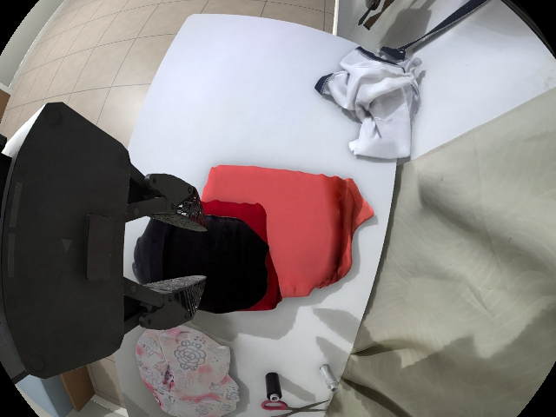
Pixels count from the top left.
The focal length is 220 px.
Between the coral folded shirt at <317, 226> and the black thread spool at <275, 384>, the distance is twenty-six centimetres.
Looking through the camera, the black thread spool at <275, 384> is about twenty-six centimetres away.
Between the red folded shirt at <253, 215> and the pink handled scissors at <264, 407>, the distance is thirty-six centimetres.
Along the camera's viewing axis, the spot at pixel <307, 359> is thirty centimetres out.
In the real scene, the spot at pixel <129, 96> and the white shirt at <387, 119> are separated by one hundred forty centimetres, point to point.
